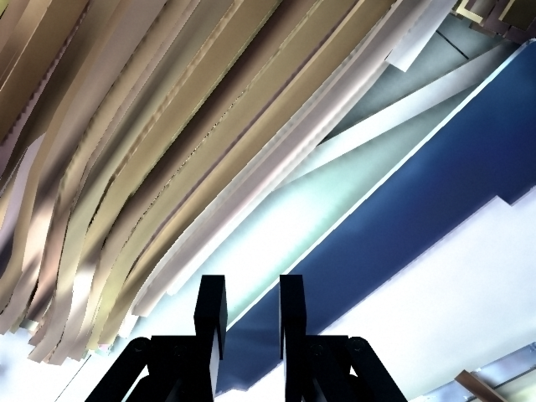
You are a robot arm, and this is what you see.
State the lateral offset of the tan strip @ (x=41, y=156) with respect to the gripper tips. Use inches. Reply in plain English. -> Lining my fingers up with the tan strip @ (x=41, y=156) takes a sideways move of 3.4 inches left.
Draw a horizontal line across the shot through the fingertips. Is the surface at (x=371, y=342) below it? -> Yes.
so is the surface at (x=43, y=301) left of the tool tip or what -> Yes.
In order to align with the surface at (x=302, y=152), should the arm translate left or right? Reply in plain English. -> Compared with the jaws, the surface at (x=302, y=152) is off to the right.
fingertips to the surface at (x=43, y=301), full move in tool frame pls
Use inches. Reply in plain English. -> In the tool frame, the offset from the fingertips to the surface at (x=43, y=301) is 4.6 inches left, 2.7 inches down and 2.5 inches forward.
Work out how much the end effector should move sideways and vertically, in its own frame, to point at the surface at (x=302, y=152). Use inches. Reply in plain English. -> To line the gripper up with the surface at (x=302, y=152) in its own frame, it should move 0.7 inches right and 1.0 inches up.
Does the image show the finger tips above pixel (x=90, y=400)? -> Yes.
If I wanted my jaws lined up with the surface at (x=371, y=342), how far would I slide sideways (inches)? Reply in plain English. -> In the left-right direction, the surface at (x=371, y=342) is displaced from the claw by 2.2 inches right.
